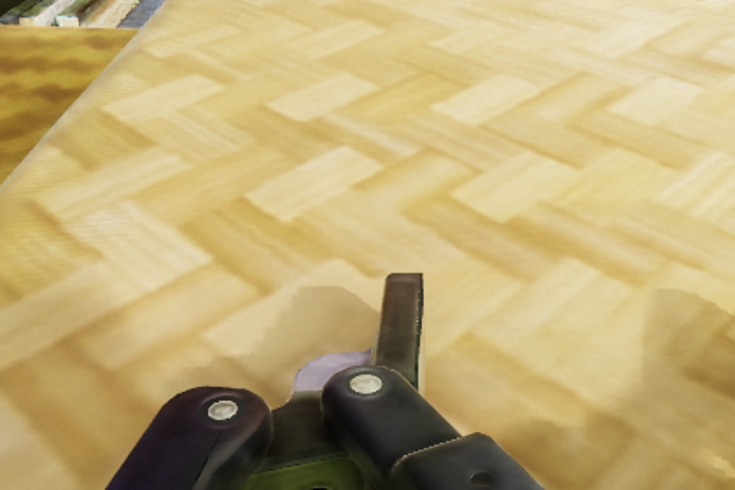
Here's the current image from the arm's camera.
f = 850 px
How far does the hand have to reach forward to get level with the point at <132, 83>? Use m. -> About 0.12 m along the axis.
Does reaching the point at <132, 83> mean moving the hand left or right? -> From what I can see, left.
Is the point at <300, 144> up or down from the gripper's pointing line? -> Move up.
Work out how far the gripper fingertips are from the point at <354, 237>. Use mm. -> Distance is 61 mm.
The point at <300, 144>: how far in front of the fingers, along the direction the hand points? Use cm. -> The point at <300, 144> is 8 cm ahead.
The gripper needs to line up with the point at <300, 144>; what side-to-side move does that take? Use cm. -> Probably 7 cm to the left.
